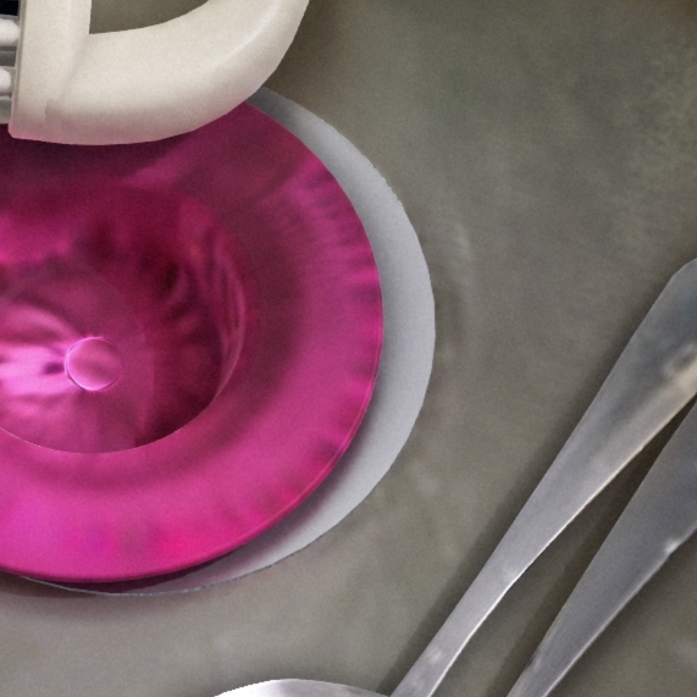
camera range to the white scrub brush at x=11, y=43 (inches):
27
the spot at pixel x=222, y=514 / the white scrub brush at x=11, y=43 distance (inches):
4
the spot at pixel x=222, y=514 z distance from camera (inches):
27
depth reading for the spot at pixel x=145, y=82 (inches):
28
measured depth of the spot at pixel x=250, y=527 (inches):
27
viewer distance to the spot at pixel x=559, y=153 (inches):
29
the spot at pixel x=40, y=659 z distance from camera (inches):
27
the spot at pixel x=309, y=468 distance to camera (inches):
28
